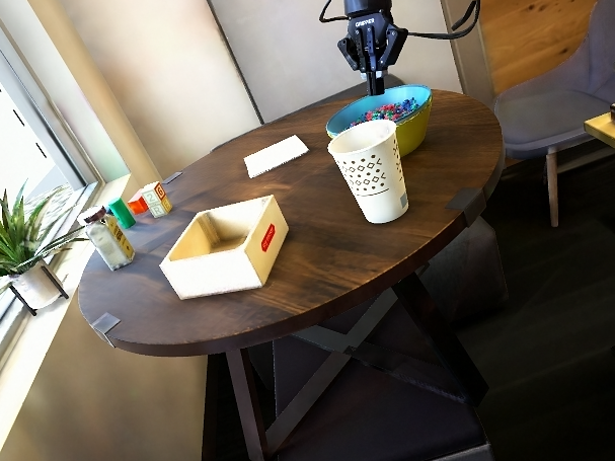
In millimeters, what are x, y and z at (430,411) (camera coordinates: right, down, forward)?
(218, 323, 913)

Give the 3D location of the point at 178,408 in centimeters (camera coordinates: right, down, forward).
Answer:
(-42.7, 59.1, 167.7)

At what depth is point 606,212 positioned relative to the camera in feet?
6.977

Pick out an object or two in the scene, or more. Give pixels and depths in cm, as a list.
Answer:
- white napkin (282,149): 104.5 cm
- cream wooden box (234,246): 75.4 cm
- green plant (7,241): 121.9 cm
- glass spice jar (112,240): 83.4 cm
- bowl (352,109): 89.5 cm
- white cup (368,168): 61.8 cm

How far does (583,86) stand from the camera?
2.139m

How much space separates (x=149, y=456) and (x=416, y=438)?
0.845 meters

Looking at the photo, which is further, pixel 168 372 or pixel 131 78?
pixel 131 78

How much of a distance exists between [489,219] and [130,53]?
1.778 metres

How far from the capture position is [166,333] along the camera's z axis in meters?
0.640

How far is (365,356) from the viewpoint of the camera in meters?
1.062

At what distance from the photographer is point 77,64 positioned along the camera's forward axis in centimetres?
197.8

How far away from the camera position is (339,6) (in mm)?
2207

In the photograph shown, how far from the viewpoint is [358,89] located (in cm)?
222.1

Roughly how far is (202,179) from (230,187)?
132 mm

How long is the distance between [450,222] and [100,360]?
1.078 meters

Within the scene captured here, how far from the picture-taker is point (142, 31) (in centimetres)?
215.6

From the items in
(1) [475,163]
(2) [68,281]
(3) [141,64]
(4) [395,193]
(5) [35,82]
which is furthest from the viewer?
(3) [141,64]

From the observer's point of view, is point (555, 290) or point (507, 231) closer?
point (555, 290)
